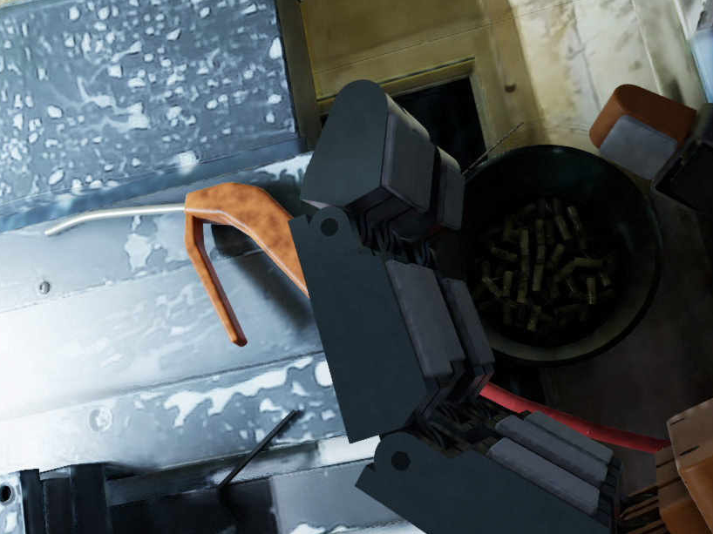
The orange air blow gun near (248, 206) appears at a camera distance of 48.7 cm.
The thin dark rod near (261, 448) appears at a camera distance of 45.3 cm.
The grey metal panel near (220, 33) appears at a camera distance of 69.2 cm.
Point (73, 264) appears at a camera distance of 54.0 cm.
